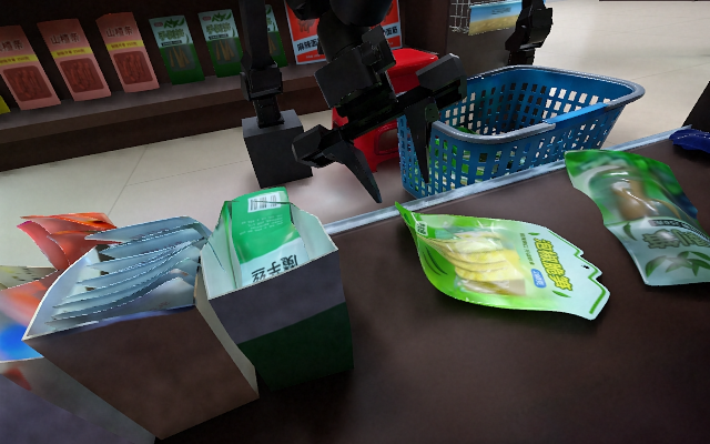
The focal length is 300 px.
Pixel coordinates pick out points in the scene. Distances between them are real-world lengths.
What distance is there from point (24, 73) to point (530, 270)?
1.636 m

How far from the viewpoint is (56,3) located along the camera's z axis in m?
1.022

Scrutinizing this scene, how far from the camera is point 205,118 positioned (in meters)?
1.120

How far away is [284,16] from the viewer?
124.1cm

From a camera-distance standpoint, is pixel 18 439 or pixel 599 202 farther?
pixel 599 202

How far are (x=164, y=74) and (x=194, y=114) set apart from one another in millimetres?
305

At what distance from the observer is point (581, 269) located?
298mm

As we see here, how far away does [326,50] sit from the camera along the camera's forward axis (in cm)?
32.0

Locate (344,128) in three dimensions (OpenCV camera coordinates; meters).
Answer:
(-0.011, -0.099, 0.317)

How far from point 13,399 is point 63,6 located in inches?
57.75

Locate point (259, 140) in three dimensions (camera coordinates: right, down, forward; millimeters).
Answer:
(-225, -191, 706)

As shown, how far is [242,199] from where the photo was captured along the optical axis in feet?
1.063

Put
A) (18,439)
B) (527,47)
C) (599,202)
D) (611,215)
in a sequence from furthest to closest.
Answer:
(527,47), (599,202), (611,215), (18,439)

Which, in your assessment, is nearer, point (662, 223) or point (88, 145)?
point (662, 223)

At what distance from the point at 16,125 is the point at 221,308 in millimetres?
1309

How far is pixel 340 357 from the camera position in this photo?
0.775ft

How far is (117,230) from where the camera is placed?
0.694 ft
